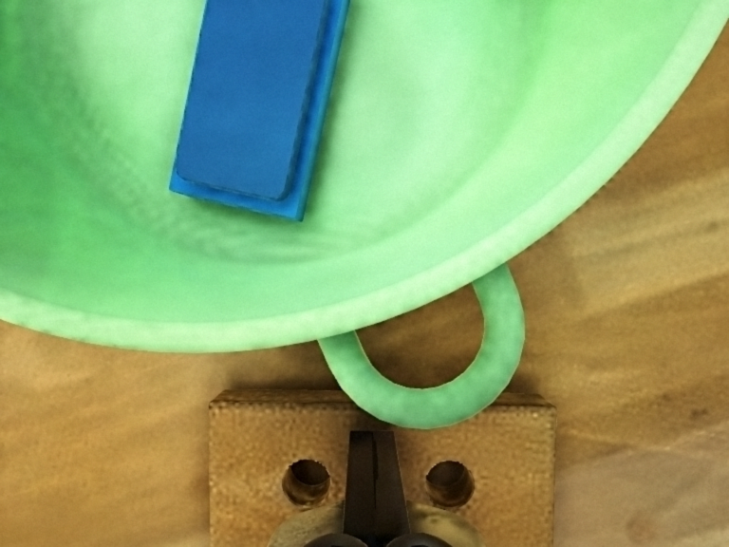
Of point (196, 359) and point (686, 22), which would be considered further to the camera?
point (196, 359)

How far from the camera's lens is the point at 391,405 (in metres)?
0.06

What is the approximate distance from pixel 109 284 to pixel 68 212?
0.106 feet

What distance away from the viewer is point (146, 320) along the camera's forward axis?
0.167ft

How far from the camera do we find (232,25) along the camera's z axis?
86 mm

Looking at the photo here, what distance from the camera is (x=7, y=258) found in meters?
0.06

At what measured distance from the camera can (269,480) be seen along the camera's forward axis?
98 millimetres

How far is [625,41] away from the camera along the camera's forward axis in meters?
0.06

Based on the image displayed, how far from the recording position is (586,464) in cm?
10.6

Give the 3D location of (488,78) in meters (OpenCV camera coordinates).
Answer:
(0.032, -0.051, 0.099)

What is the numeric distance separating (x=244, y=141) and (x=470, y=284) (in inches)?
2.68

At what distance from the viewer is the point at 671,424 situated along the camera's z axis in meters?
0.10

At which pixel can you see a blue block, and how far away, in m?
(271, 158), 0.087 m

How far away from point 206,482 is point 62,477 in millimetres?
42

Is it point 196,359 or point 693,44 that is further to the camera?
point 196,359

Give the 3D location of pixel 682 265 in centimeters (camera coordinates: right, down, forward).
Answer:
(8.7, -0.2, 10.3)

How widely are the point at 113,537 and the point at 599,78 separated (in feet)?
0.53
